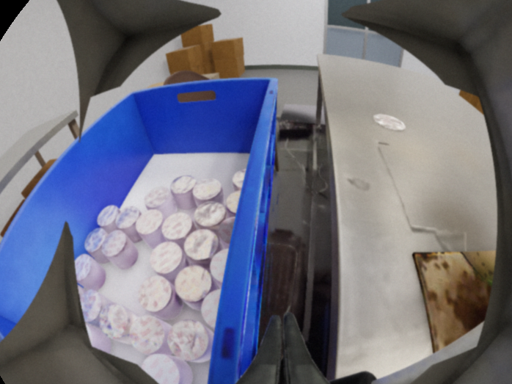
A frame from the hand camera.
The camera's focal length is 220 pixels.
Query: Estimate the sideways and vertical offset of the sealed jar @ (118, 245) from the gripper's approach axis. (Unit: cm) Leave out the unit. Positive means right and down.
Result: [-31.0, 11.6]
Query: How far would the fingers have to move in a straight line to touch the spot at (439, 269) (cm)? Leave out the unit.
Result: 20.2
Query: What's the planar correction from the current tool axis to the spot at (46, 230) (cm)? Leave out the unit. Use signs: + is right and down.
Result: [-42.5, 4.9]
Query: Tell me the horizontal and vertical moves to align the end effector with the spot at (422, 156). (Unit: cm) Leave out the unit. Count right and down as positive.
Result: [26.5, -3.7]
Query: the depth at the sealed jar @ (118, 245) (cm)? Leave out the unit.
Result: 34.6
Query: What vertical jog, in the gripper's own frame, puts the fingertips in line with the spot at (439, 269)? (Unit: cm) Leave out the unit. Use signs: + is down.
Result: 5.1
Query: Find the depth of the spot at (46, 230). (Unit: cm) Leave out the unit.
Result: 24.8
